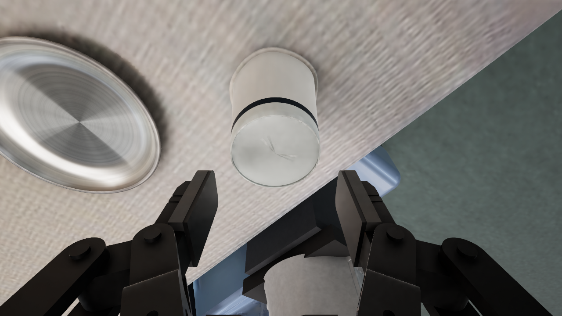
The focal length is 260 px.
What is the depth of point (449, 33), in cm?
18.6
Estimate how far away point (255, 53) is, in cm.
18.7
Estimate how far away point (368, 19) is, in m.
0.179
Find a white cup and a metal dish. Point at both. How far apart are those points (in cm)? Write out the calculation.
White cup: at (264, 77), depth ~ 16.1 cm
Metal dish: at (42, 107), depth ~ 20.8 cm
Difference in the image plane ~ 18.1 cm
Depth difference = 20.8 - 16.1 = 4.7 cm
Distance = sqrt(difference in the image plane**2 + depth difference**2) = sqrt(18.1**2 + 4.7**2) = 18.7 cm
